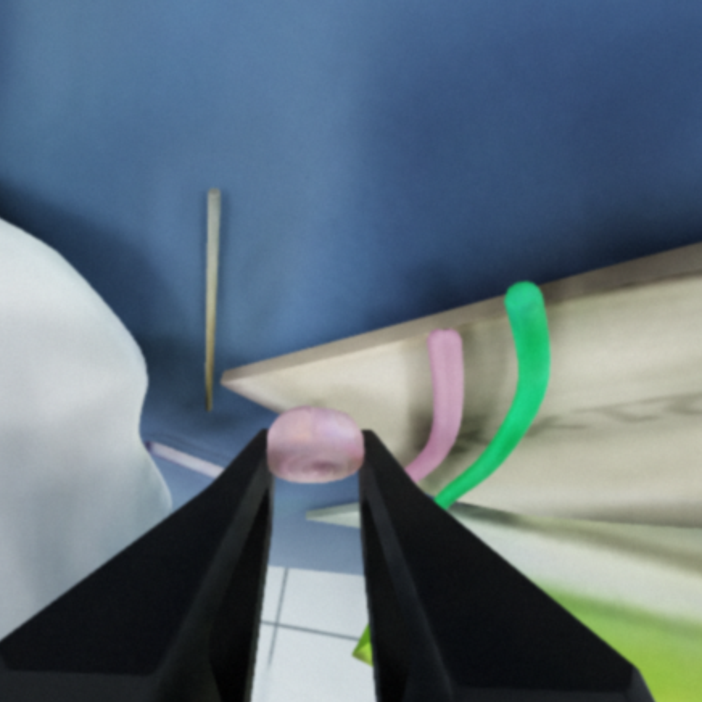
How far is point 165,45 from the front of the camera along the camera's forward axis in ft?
0.217

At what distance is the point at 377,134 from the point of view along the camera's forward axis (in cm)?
7.4

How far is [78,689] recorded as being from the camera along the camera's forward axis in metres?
0.038

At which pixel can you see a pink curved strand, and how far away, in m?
[440,340], 0.091 m

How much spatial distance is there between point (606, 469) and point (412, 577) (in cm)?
10.4

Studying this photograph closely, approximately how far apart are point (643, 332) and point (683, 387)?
0.021 m

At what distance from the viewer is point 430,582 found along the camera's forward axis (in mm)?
57

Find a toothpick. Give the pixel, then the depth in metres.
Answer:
(214, 250), 0.092 metres

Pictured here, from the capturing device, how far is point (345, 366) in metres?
0.113

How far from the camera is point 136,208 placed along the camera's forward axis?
8.9cm

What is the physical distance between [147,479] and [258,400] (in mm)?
39

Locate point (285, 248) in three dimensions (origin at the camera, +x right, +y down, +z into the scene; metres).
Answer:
(-0.014, -0.020, 0.093)

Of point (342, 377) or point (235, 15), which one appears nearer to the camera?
point (235, 15)

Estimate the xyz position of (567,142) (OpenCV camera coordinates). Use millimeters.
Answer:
(30, -29, 73)

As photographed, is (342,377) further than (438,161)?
Yes

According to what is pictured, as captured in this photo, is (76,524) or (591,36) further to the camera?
(76,524)

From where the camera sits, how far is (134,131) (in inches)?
3.00

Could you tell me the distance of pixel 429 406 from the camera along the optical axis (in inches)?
4.90

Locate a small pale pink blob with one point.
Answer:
[322, 435]
